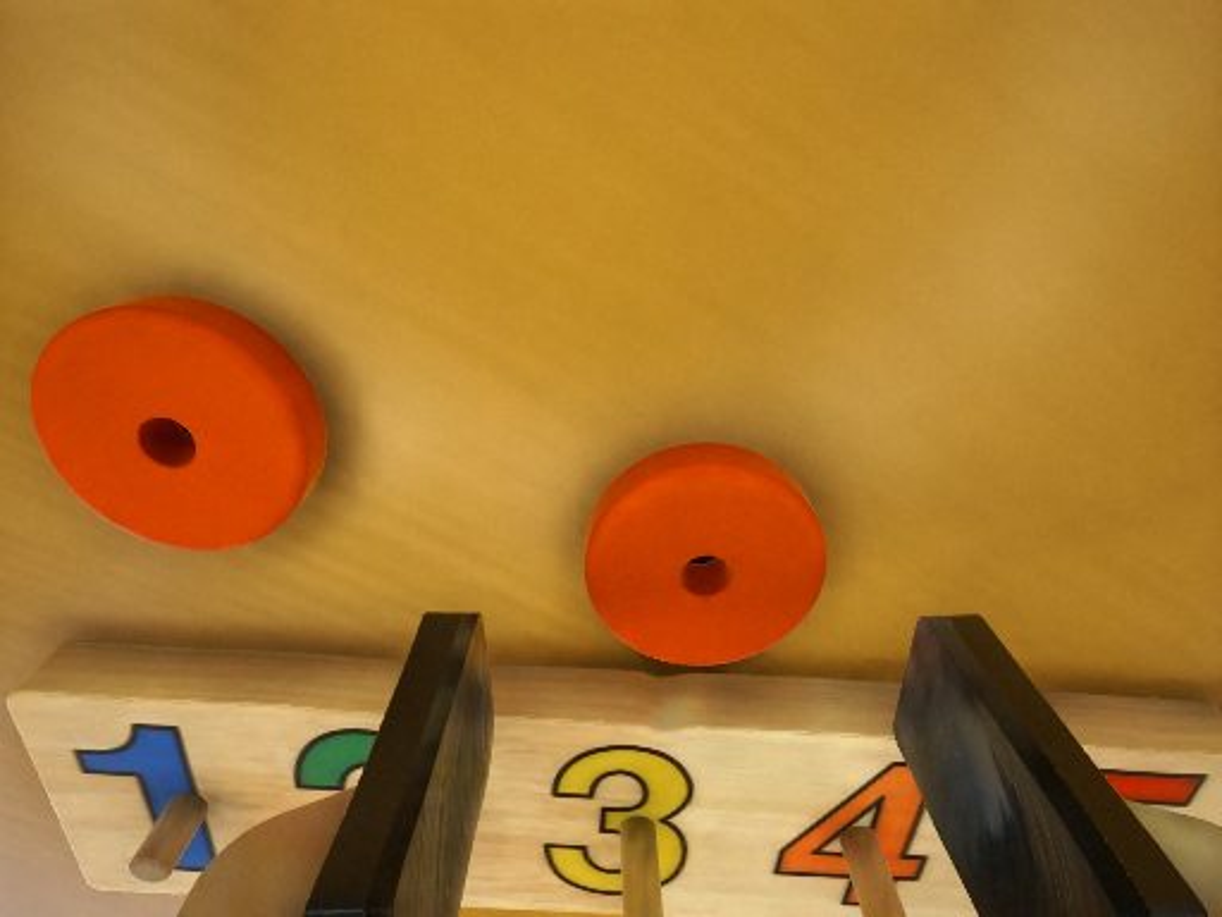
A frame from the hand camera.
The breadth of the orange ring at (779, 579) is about 36 mm.
